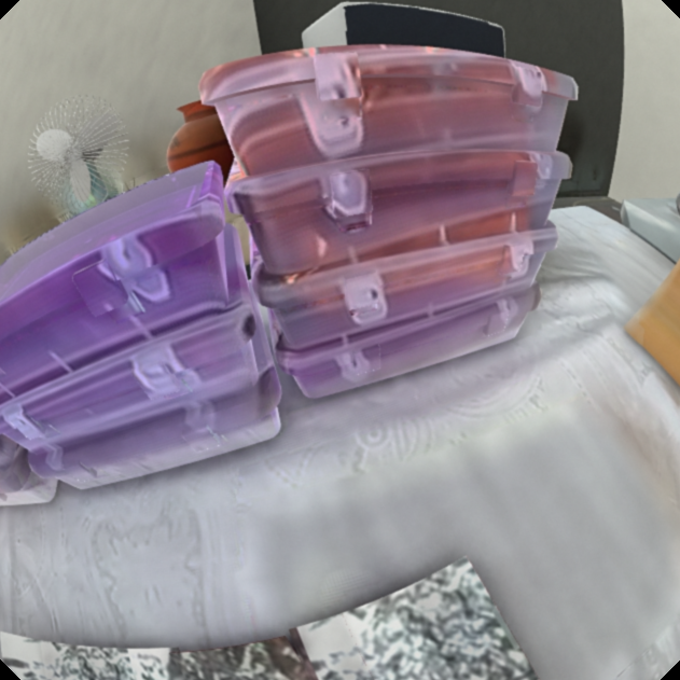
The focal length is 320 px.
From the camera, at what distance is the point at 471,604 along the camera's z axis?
0.257ft

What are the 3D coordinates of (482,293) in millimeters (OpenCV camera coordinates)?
(77, -25, 161)

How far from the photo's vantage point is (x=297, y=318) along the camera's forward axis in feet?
0.46

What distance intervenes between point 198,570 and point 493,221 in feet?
0.70

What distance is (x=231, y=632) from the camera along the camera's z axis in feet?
0.30

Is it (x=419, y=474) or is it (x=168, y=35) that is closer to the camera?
(x=419, y=474)

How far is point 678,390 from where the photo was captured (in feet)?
0.45

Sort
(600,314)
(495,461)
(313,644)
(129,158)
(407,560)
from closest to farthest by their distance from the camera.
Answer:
(313,644) < (407,560) < (495,461) < (600,314) < (129,158)

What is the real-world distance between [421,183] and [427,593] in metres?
0.15

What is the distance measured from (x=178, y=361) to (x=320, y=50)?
0.376ft

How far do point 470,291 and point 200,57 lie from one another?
149.0 centimetres

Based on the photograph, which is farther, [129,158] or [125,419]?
[129,158]

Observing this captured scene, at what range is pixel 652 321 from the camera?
0.16 m

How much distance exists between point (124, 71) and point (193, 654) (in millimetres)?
1646

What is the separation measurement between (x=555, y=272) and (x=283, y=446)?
277 mm

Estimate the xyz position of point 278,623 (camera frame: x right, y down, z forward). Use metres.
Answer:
(-0.026, 0.117, 0.095)

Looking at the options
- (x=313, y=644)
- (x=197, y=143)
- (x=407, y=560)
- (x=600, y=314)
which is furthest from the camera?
(x=197, y=143)

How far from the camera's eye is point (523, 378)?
17.3cm

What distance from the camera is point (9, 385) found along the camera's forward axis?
0.283ft

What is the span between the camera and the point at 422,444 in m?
0.15

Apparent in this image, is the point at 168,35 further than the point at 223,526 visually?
Yes

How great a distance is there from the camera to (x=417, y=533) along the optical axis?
0.12 metres

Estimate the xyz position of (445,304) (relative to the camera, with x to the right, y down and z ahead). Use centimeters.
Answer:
(5.4, -1.8, 15.9)
